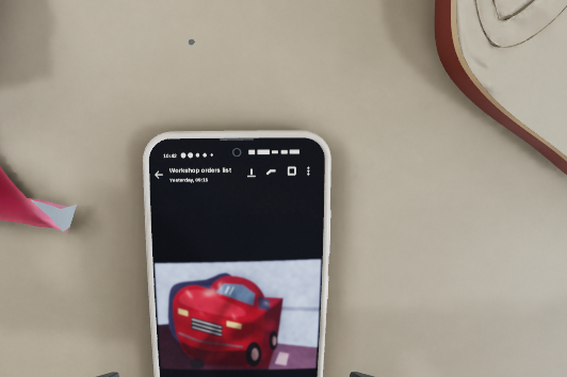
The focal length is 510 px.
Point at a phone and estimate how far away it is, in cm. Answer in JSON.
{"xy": [232, 314], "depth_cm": 22.4}
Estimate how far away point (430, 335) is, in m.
0.235
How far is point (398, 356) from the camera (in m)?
0.237
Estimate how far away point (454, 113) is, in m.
0.220
